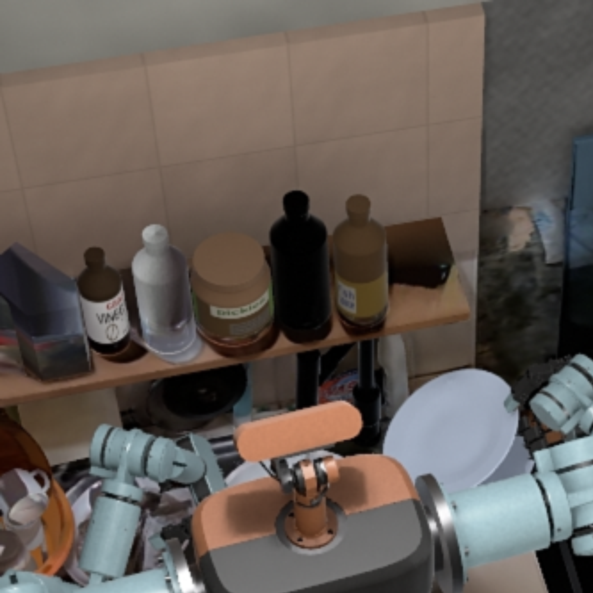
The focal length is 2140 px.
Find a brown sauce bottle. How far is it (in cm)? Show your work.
Pixel: (369, 298)
Edge pixels: (334, 272), (385, 270)
Size in pixels = sqrt((385 - 334)^2 + (272 - 270)^2) = 51 px
Physical size: about 7.5 cm
Distance from the camera = focal length * physical size / size in pixels = 2140 * 7.5 / 51 = 314.7 cm
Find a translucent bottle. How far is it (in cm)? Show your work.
Pixel: (171, 312)
Edge pixels: (137, 303), (191, 295)
Size in pixels = sqrt((191 - 137)^2 + (303 - 295)^2) = 55 px
Physical size: about 7.9 cm
Distance from the camera = focal length * physical size / size in pixels = 2140 * 7.9 / 55 = 307.4 cm
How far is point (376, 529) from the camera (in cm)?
271.3
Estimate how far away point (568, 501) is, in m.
2.83
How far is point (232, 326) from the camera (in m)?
3.15
